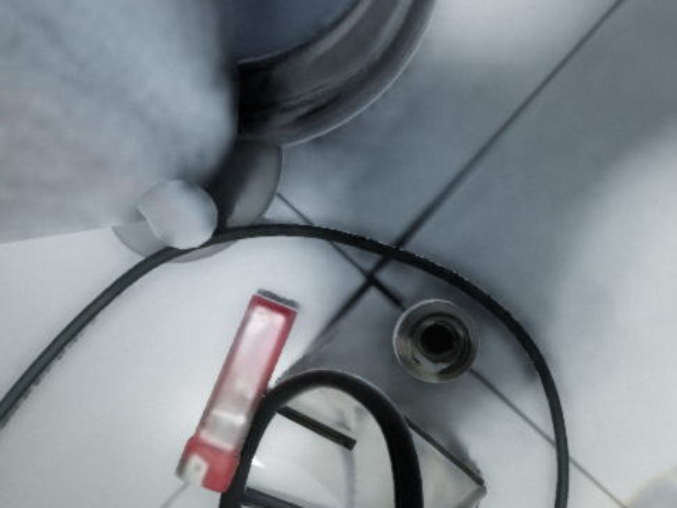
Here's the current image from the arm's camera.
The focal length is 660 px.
Need to know if the spot at (144, 125) is further from the camera than the red rectangular block at (249, 345). Yes or no?
no
Can you tell how far the small hollow metal cylinder at (449, 339) is from the camera? Measure in inches. No need to be exact.
11 inches.
Find the distance between the spot at (421, 365) and the camera. Measure in inches. No need to be exact.
About 11 inches from the camera.
Estimate the distance from the camera to the spot at (270, 45). Measure in inches. No need to be exact.
Its depth is about 11 inches.
Tell which is farther away: the spot at (203, 435) or the spot at (220, 73).
That's the spot at (203, 435).
Which one is less deep in the scene, the spot at (244, 182) or the spot at (64, 210)?
It looks like the spot at (64, 210) is nearer.
